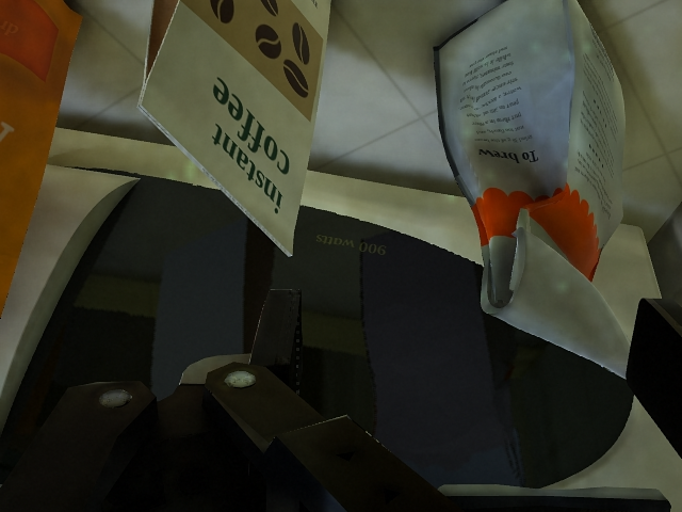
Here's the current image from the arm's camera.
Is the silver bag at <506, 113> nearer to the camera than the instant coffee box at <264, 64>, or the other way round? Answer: The instant coffee box
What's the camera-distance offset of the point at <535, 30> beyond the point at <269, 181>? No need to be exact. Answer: About 7 cm
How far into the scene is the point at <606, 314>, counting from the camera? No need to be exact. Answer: About 30 cm
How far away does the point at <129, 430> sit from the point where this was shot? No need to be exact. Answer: About 10 cm
